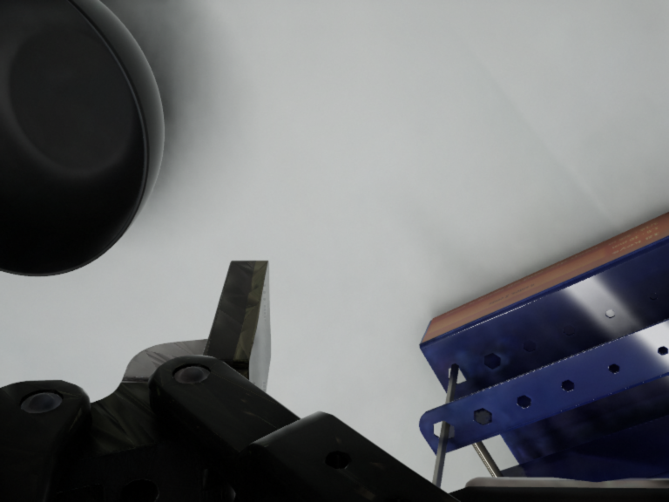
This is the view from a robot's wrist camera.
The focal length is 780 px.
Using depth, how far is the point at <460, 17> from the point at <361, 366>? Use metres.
About 0.208 meters.

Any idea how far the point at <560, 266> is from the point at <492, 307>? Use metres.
I'd say 0.040 meters.

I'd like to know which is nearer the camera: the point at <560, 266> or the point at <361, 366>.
The point at <560, 266> is the nearer one.

